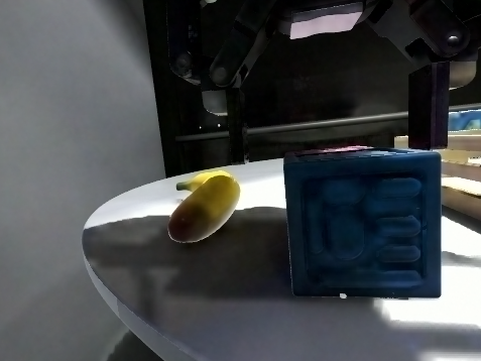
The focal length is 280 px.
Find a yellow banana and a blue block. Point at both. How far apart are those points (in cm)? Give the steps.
Yellow banana: pixel (205, 216), depth: about 17.6 cm
Blue block: pixel (356, 213), depth: about 10.3 cm
Offset across the image: about 6.4 cm
Depth offset = 17.6 - 10.3 = 7.3 cm
Distance = sqrt(offset across the image^2 + depth offset^2) = sqrt(6.4^2 + 7.3^2) = 9.7 cm
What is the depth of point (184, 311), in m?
0.110
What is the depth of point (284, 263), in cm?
14.3
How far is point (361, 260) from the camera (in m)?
0.106
